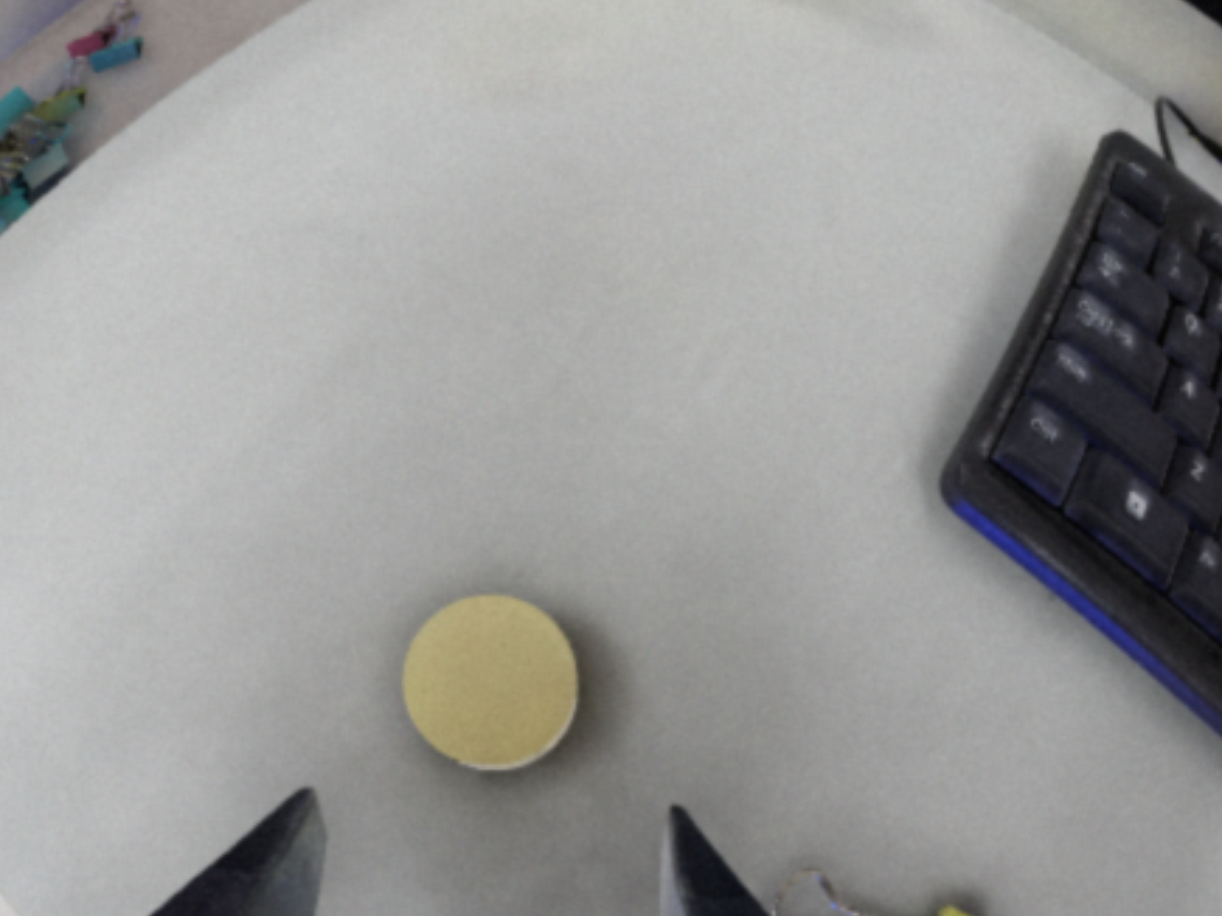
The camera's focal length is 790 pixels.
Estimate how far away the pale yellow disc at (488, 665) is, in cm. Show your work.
True size ~ 3.2 cm
Edges: (488, 595), (488, 769)
Apparent size = 769 - 595 = 174 px
Distance from the camera = focal length * true size / apparent size = 790 * 3.2 / 174 = 14.5 cm
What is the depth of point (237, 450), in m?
0.170
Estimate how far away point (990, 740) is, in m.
0.145
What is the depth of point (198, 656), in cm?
15.2
